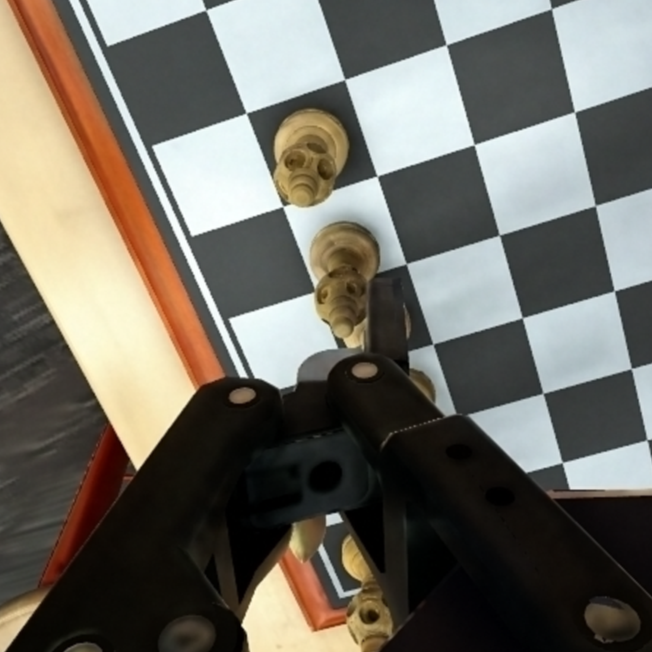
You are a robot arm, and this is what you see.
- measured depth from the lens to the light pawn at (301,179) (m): 0.245
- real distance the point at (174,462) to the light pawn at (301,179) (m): 0.156
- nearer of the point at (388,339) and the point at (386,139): point at (388,339)
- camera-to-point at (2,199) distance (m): 0.336
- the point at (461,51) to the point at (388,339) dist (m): 0.184
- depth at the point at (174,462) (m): 0.103
